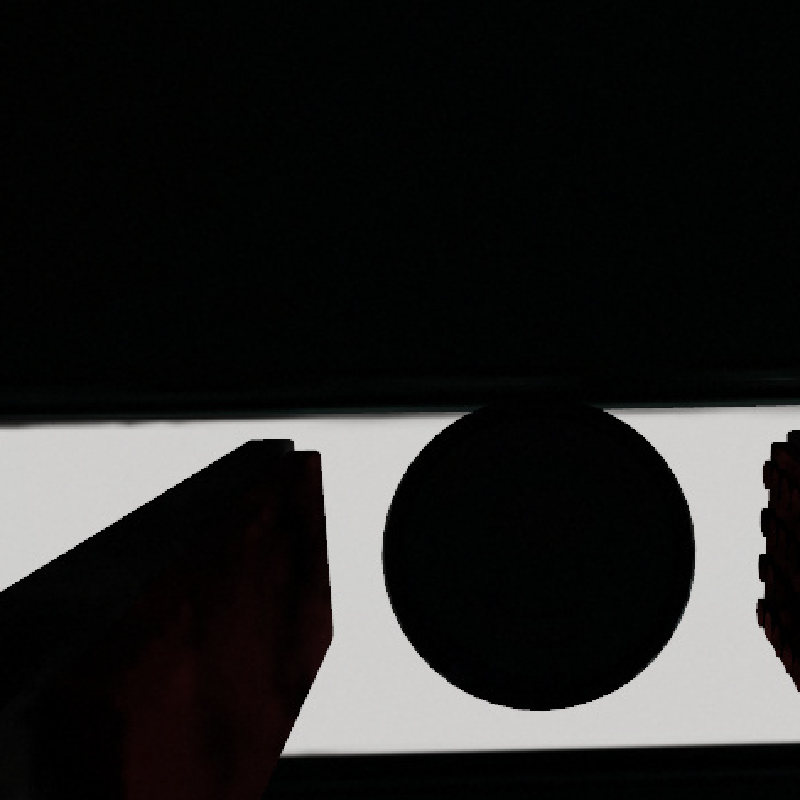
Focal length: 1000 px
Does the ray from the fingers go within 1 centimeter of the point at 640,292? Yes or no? no
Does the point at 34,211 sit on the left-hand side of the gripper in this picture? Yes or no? yes
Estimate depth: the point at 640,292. 12.8 centimeters
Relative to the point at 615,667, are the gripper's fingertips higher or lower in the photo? higher
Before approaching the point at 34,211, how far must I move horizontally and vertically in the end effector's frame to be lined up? left by 6.3 centimeters, up by 3.5 centimeters
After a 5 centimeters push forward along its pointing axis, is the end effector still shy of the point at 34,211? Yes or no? no
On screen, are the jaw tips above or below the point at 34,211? below
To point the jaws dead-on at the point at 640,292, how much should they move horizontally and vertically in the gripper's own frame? right by 1.3 centimeters, up by 2.5 centimeters
